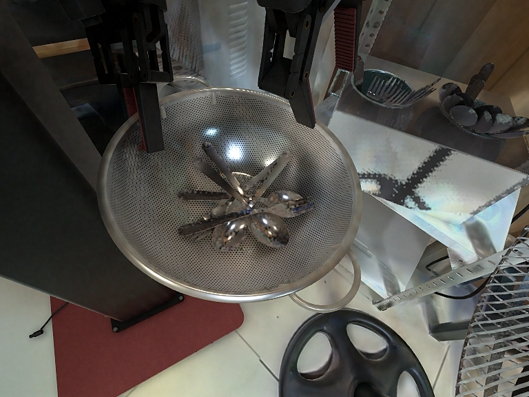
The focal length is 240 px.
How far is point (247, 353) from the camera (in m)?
0.691
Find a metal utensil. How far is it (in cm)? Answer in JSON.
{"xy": [183, 231], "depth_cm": 30.1}
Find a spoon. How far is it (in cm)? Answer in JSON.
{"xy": [449, 91], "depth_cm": 39.6}
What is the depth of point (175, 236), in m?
0.302
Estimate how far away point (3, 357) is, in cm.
63.0
